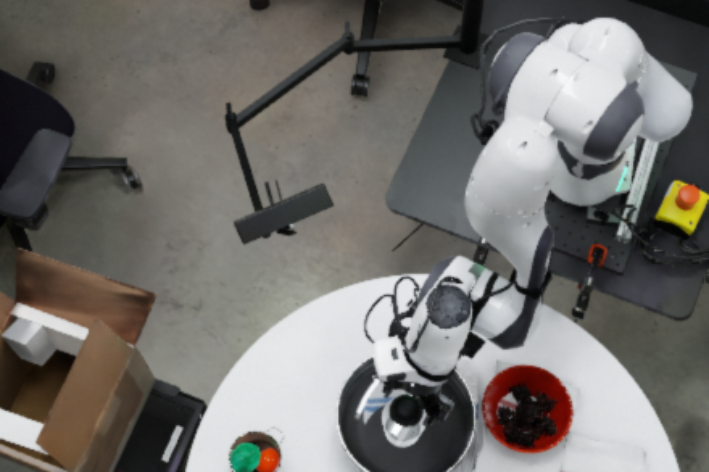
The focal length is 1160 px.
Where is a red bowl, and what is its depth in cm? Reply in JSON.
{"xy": [543, 384], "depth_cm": 212.5}
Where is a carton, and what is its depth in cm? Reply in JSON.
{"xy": [44, 358], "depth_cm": 229.2}
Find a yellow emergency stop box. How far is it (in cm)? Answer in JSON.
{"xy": [677, 221], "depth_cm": 209.5}
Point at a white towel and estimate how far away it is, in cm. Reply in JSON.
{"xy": [608, 467], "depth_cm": 207.9}
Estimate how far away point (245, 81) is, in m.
3.252
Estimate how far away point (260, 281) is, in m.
3.009
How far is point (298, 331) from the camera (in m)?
2.223
